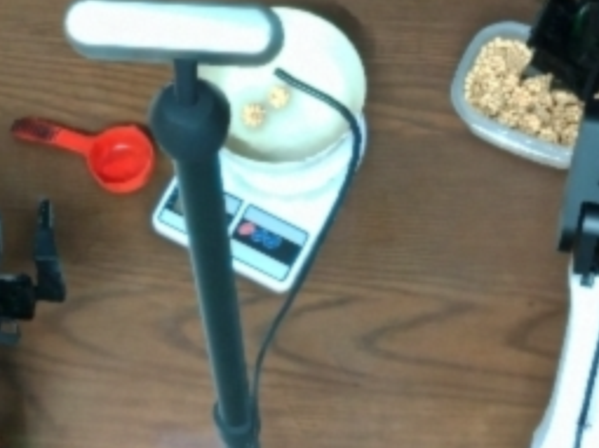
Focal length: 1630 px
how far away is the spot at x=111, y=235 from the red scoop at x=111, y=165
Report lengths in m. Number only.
0.07
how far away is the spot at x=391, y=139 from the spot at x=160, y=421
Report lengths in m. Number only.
0.37
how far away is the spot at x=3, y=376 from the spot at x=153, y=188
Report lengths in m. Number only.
0.24
